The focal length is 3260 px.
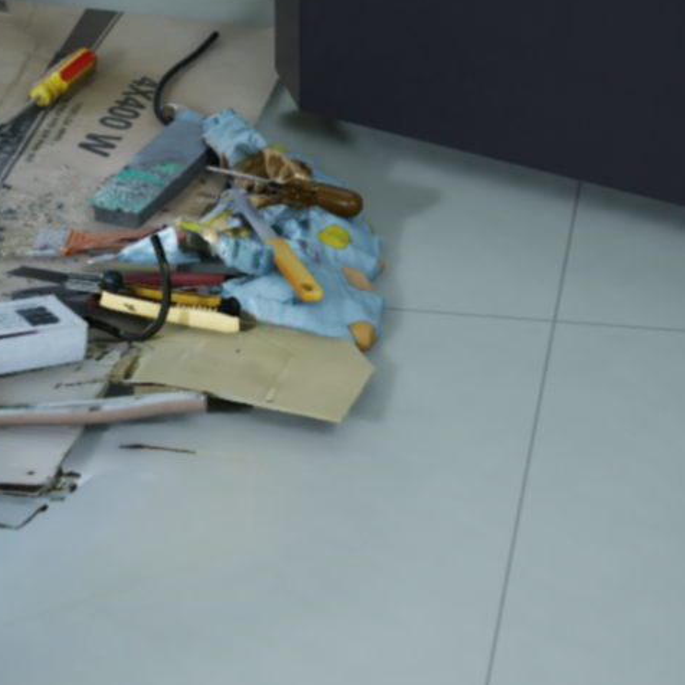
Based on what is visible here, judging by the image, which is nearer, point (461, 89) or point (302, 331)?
point (302, 331)

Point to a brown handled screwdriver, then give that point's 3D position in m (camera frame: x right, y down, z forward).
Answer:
[300, 190], at (-0.035, -0.124, 2.671)

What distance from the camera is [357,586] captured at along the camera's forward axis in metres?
2.25

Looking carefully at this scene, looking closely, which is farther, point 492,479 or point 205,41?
point 205,41

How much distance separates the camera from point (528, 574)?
2265 millimetres

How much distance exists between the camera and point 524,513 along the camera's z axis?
7.657 ft

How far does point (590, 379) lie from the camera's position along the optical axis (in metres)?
2.50

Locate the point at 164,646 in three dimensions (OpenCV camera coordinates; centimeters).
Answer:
(-11.9, 20.4, 218.7)

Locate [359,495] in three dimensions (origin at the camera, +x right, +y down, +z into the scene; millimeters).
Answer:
(12, 110, 2353)

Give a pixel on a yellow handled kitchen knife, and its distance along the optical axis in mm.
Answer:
[271,238], 2608 mm

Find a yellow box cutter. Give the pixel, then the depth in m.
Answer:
(94, 282), 2.541 m

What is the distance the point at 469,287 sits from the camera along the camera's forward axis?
2.63 metres

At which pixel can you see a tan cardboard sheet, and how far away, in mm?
(262, 372), 2459 mm

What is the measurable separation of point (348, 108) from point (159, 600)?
2.239ft

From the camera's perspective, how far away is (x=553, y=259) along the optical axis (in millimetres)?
2668

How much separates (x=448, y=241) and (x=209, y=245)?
0.21 metres

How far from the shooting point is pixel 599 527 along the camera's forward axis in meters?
2.32

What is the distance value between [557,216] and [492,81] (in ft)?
0.42

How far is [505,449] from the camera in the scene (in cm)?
240.9

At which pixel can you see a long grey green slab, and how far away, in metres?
[183, 153], 2.769 metres

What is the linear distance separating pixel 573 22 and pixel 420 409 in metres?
0.38

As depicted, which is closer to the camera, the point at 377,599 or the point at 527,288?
the point at 377,599
